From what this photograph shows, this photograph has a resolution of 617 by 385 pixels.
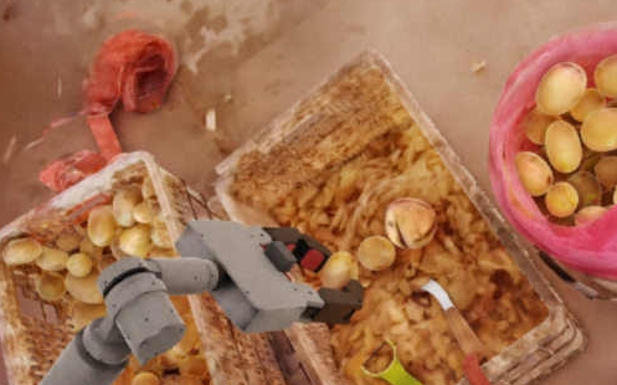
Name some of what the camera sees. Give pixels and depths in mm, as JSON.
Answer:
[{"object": "red bag", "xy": [140, 60], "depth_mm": 2046}, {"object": "potato", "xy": [401, 215], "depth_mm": 1515}, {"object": "peel basket", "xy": [368, 76], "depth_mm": 1568}]

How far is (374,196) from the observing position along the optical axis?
1.61m

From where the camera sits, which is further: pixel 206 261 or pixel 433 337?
pixel 433 337

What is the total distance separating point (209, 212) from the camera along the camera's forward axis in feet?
5.87

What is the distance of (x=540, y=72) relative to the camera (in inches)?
51.15

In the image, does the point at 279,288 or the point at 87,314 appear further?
the point at 87,314

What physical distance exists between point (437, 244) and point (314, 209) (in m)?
0.27

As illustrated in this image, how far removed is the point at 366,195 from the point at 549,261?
37.5cm

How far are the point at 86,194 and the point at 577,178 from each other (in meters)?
0.84

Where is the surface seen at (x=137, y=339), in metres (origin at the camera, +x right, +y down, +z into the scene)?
(-0.194, 0.167, 1.128)

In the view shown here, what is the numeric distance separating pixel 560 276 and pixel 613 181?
17.1cm

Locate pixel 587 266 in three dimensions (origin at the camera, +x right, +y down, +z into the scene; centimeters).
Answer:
(35.2, 9.3, 121.9)

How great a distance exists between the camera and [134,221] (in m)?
1.71

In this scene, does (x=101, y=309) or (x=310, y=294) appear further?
(x=101, y=309)

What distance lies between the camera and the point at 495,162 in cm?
128.4

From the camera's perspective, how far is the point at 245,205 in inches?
65.78

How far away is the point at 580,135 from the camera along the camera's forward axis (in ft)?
4.33

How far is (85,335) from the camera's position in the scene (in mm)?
1193
